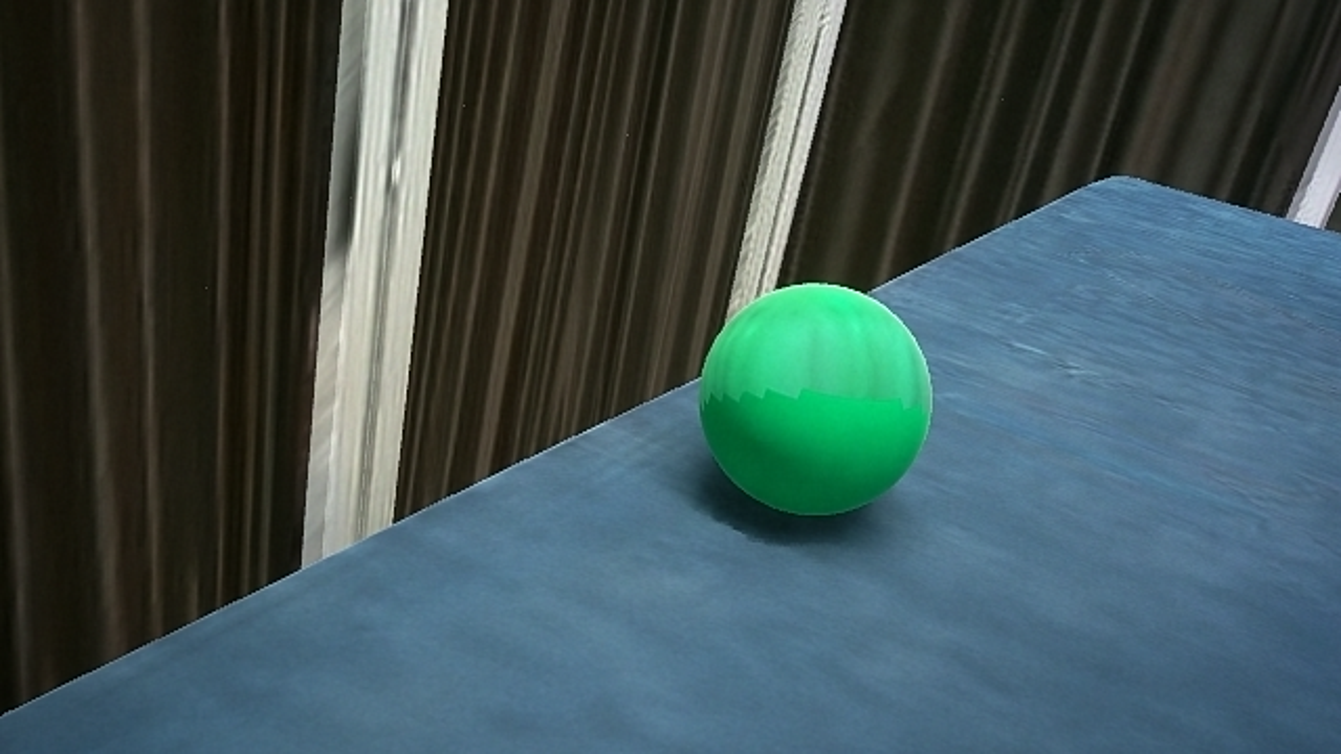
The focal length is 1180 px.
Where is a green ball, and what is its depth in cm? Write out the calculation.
Location: (828, 375)
Edge pixels: (698, 400), (932, 400)
Size in the image = 932 − 698 = 234 px
Physical size ≈ 6.1 cm
Distance from the camera = focal length × physical size / size in the image = 1180 × 6.1 / 234 = 30.8 cm
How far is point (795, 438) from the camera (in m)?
0.294
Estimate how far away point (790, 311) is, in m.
0.303
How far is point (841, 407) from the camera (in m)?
0.292
